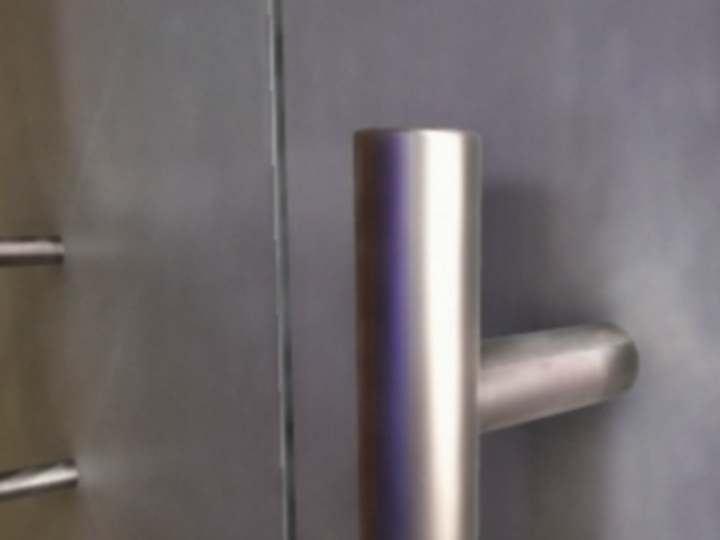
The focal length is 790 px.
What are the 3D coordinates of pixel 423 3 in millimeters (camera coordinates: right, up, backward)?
(10, 40, -121)

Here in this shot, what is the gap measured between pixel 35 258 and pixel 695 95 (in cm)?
24.0

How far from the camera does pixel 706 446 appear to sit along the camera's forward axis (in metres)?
0.082

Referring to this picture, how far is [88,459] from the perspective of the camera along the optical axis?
0.278 m

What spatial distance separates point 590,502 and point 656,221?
0.038 metres

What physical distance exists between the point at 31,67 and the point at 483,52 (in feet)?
0.747

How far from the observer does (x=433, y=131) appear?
0.228 ft

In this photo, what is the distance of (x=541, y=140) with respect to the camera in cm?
10.2

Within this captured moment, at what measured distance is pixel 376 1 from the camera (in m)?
0.131

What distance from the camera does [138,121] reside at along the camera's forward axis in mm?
220

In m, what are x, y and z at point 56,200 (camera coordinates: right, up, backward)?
(-0.095, 0.022, -0.285)

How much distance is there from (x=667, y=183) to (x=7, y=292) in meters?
0.316

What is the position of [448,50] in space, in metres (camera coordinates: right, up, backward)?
(0.014, 0.032, -0.116)

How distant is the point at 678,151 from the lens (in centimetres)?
8.4

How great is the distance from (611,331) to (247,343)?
4.01 inches

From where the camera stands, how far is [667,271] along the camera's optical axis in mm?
86

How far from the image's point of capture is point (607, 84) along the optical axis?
0.092m
